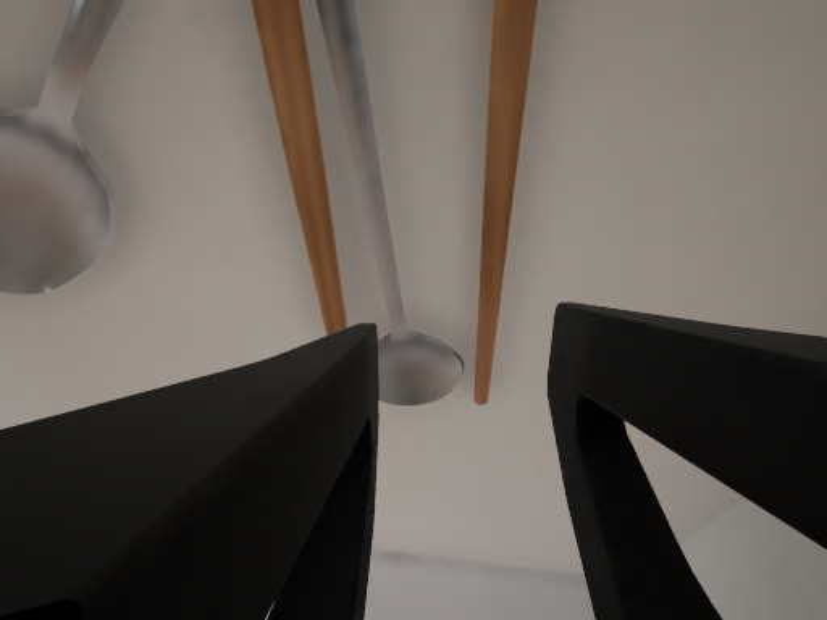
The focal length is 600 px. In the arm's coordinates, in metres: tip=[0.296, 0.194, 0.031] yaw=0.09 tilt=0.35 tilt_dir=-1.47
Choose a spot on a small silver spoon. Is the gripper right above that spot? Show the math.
Small silver spoon: at (417, 377)
Where the gripper would land: (445, 131)
Offset right in the picture ≈ -0.006 m
Offset up in the picture ≈ -0.081 m
Picture right, in the arm's axes = (cos(yaw), sin(yaw)) = (cos(0.09), sin(0.09)) = (0.996, 0.090)
Picture up, in the arm's axes = (-sin(yaw), cos(yaw)) = (-0.090, 0.996)
Move = offset right × picture right + offset up × picture up = -0.006 × (0.996, 0.090) + (-0.081) × (-0.090, 0.996) = (0.001, -0.081) m
Goal = tip + move = (0.296, 0.194) + (0.001, -0.081) = (0.297, 0.113) m
Distance to move = √(0.001² + (-0.081)²) = 0.081 m
Lined up (within 0.02 m)? 0.081 ≥ 0.02, so no
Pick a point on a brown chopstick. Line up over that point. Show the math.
Brown chopstick: at (296, 83)
Where the gripper would land: (445, 131)
Offset right in the picture ≈ -0.028 m
Offset up in the picture ≈ 0.018 m
Picture right, in the arm's axes = (cos(yaw), sin(yaw)) = (cos(0.09), sin(0.09)) = (0.996, 0.090)
Picture up, in the arm's axes = (-sin(yaw), cos(yaw)) = (-0.090, 0.996)
Move = offset right × picture right + offset up × picture up = -0.028 × (0.996, 0.090) + 0.018 × (-0.090, 0.996) = (-0.030, 0.015) m
Goal = tip + move = (0.296, 0.194) + (-0.030, 0.015) = (0.266, 0.209) m
Distance to move = √((-0.030)² + 0.015²) = 0.034 m
Lined up before the move (within 0.02 m)? 0.034 ≥ 0.02, so no
